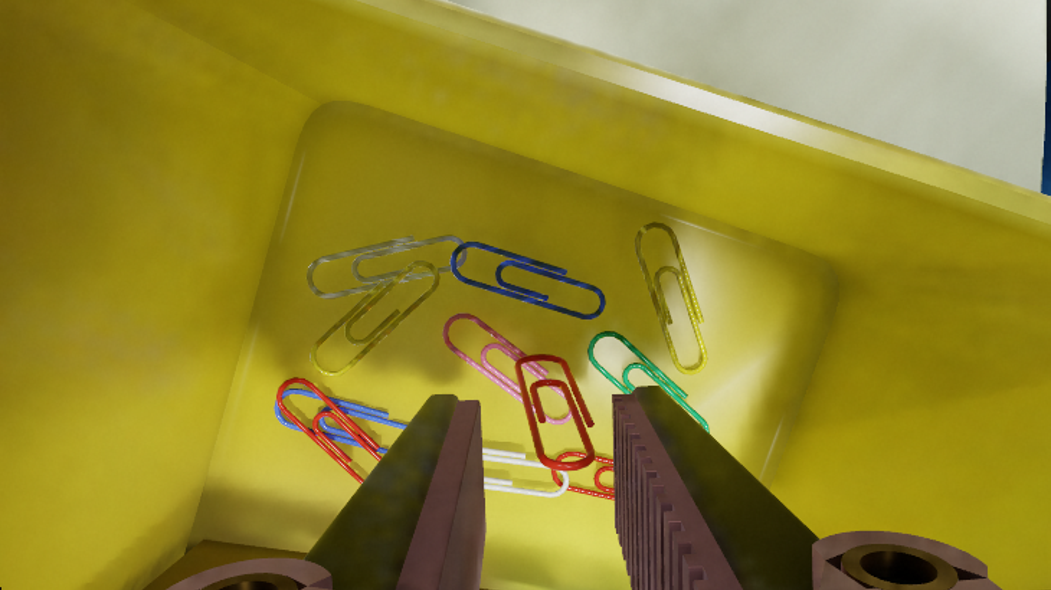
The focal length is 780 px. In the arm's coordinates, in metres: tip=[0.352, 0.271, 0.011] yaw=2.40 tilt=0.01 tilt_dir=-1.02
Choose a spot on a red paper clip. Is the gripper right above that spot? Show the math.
Red paper clip: pixel (589, 461)
Where the gripper would land: (542, 372)
Offset right in the picture: about 0.007 m
Offset up in the picture: about -0.003 m
Picture right, in the arm's axes = (cos(yaw), sin(yaw)) = (cos(2.40), sin(2.40)) = (-0.737, 0.675)
Picture up, in the arm's axes = (-sin(yaw), cos(yaw)) = (-0.675, -0.737)
Move = offset right * picture right + offset up * picture up = 0.007 * (-0.737, 0.675) + (-0.003) * (-0.675, -0.737) = (-0.003, 0.007) m
Goal = tip + move = (0.352, 0.271) + (-0.003, 0.007) = (0.349, 0.278) m
Distance to move = sqrt((-0.003)^2 + 0.007^2) = 0.008 m
Lined up (within 0.02 m)? 0.008 < 0.02, so yes
